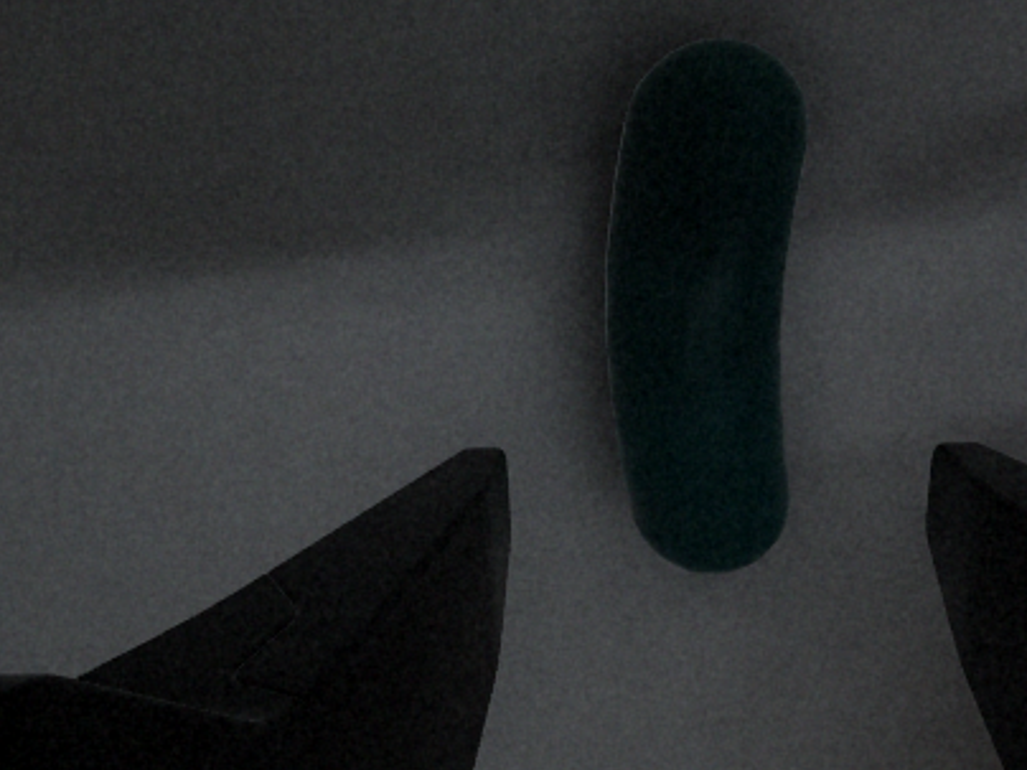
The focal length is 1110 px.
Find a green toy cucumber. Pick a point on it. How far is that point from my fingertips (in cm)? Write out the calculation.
Where the fingertips would meet: pixel (716, 497), depth ≈ 11.1 cm
Green toy cucumber: pixel (685, 273), depth ≈ 13.4 cm
Forward = object depth − fingertip depth = 13.4 − 11.1 = 2.3 cm
Right of the fingertips ≈ -0.1 cm
Down from the fingertips ≈ -2.4 cm
Total distance = √(forward² + right² + down²) = √(2.3² + (-0.1)² + (-2.4)²) = 3.3 cm
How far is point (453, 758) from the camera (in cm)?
8.7
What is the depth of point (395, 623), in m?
0.072
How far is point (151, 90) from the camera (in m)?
0.147
